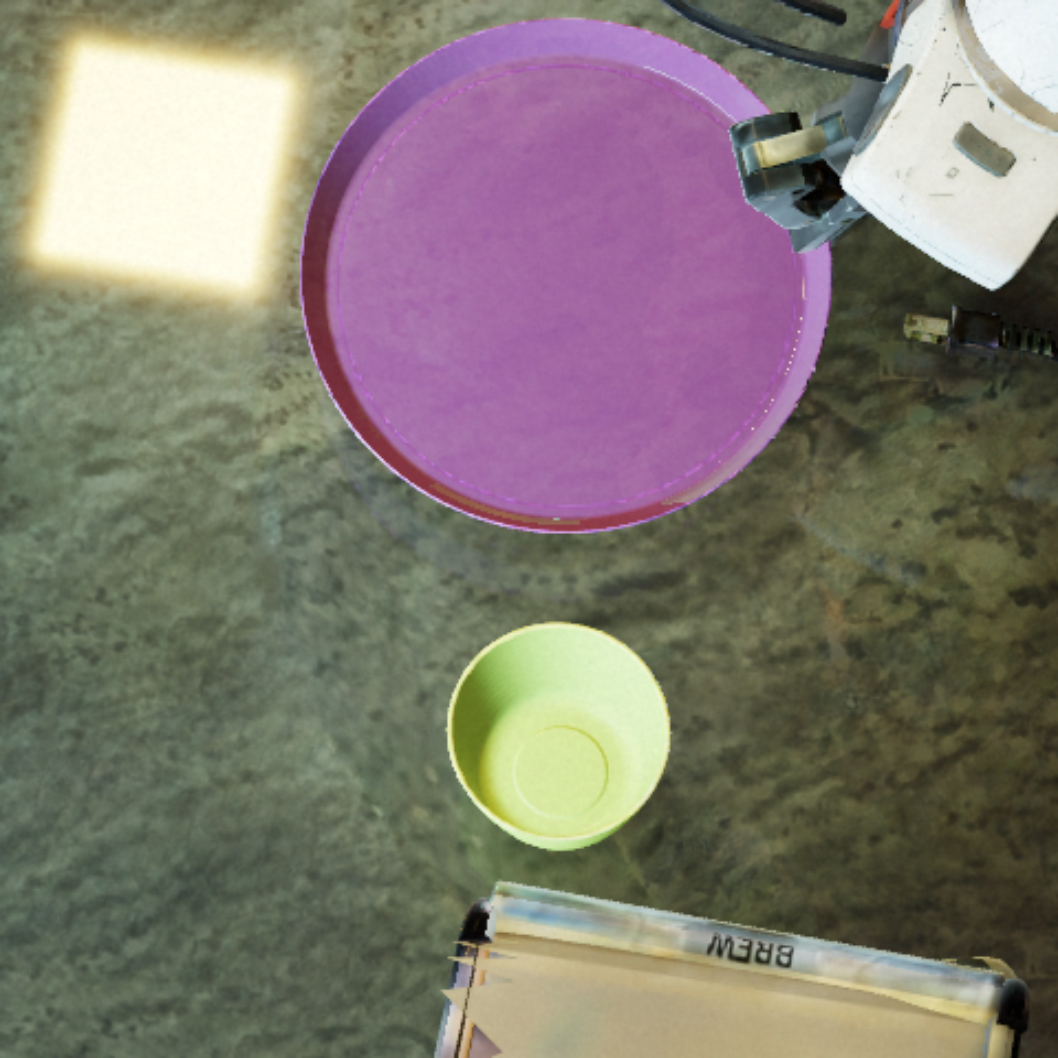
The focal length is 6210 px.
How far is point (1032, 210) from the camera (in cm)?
197.7
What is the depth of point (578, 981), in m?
1.83
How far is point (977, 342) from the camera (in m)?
2.21
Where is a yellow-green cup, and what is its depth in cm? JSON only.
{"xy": [594, 708], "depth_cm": 219.8}
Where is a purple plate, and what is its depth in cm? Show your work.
Position in the image: (576, 276)
Edge pixels: (453, 42), (669, 513)
Apparent size = sqrt((669 - 453)^2 + (513 - 42)^2) = 518 px
True size ≈ 18.4 cm
Distance = focal length * true size / apparent size = 6210 * 18.4 / 518 = 220.6 cm
